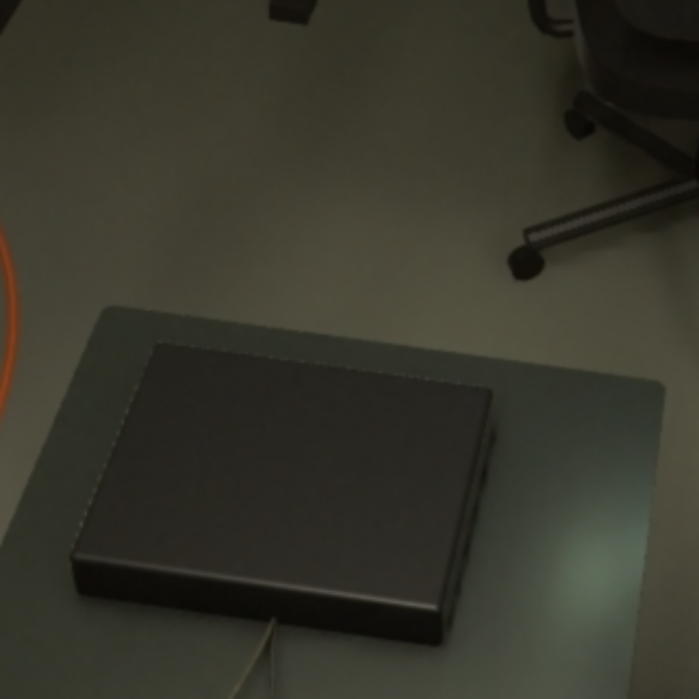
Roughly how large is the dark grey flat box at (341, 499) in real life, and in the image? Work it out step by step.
Physical size ≈ 33.5 cm
Edges: (104, 465), (470, 518)
Size in the image = sqrt((470 - 104)^2 + (518 - 465)^2) = 370 px
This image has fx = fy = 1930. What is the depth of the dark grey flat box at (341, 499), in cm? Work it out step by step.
Distance from the camera = focal length * physical size / size in the image = 1930 * 33.5 / 370 = 174.7 cm
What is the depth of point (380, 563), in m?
1.690
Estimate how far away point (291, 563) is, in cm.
168.4
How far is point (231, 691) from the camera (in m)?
1.663
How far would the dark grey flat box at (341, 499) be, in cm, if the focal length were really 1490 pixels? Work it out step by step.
Distance from the camera = focal length * physical size / size in the image = 1490 * 33.5 / 370 = 134.9 cm
